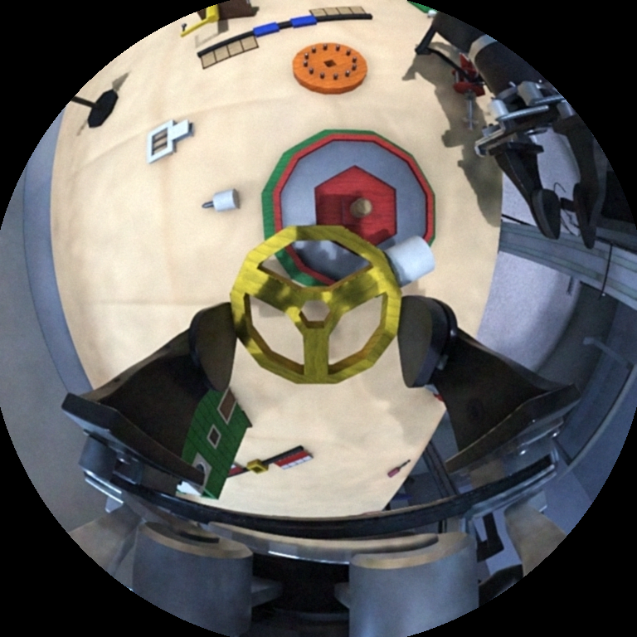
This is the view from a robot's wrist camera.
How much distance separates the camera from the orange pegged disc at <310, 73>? 12.9 centimetres or so.
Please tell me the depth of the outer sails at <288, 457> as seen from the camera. It's about 33.0 centimetres away.
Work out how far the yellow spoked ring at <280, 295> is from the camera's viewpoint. Depth: 10.6 centimetres.
